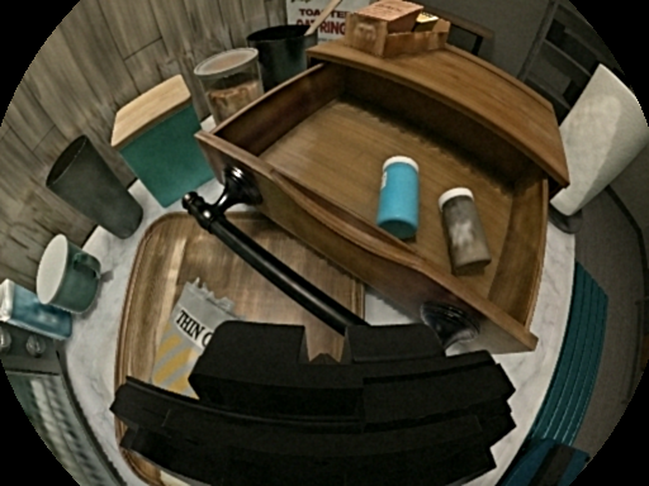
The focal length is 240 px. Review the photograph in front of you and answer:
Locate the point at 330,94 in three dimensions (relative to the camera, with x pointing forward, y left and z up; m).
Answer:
(0.340, -0.009, 0.246)

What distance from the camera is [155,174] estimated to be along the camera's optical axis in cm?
25.9

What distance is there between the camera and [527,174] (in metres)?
0.244

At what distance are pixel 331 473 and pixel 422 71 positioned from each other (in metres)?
0.366

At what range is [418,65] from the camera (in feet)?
0.820

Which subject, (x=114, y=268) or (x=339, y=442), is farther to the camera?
(x=114, y=268)

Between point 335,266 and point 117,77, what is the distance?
449mm

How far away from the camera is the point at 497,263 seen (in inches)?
9.08

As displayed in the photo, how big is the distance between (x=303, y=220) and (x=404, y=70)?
23.9 cm

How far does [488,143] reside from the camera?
0.902 ft

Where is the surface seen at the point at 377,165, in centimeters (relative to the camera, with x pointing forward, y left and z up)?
(29.0, -6.8, 10.0)

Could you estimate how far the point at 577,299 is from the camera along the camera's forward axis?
0.311m

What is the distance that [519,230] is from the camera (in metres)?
0.213

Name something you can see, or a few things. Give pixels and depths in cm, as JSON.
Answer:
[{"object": "wooden caddy", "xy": [391, 44], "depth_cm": 23.6}, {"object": "brown wooden drawer", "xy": [304, 141], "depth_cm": 31.0}, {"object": "blue container", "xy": [399, 205], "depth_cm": 21.3}, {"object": "dark round container", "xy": [105, 201], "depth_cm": 22.3}, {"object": "green mug", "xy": [77, 281], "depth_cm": 20.9}]

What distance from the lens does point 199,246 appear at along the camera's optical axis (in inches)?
10.84

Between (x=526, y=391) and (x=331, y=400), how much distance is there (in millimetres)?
359

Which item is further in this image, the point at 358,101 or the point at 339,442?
the point at 358,101
